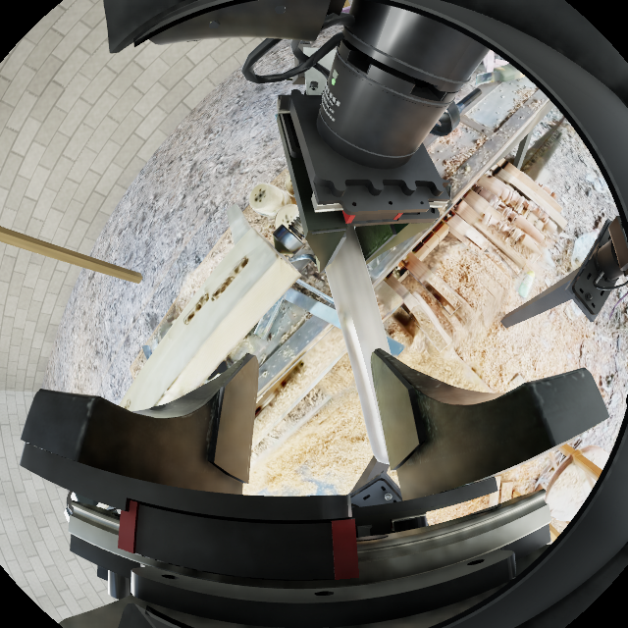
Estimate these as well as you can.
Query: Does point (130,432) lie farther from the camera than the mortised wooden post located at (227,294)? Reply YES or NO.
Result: NO
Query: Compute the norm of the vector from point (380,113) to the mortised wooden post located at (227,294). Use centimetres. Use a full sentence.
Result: A straight line from point (380,113) to the mortised wooden post located at (227,294) would be 29.4 cm long.
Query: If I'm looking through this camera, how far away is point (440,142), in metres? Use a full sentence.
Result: Point (440,142) sits 0.463 m from the camera.
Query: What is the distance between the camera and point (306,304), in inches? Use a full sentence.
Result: The distance from the camera to point (306,304) is 20.2 in.
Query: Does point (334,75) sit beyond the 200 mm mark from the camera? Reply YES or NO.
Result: NO
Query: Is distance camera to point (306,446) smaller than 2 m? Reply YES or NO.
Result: YES
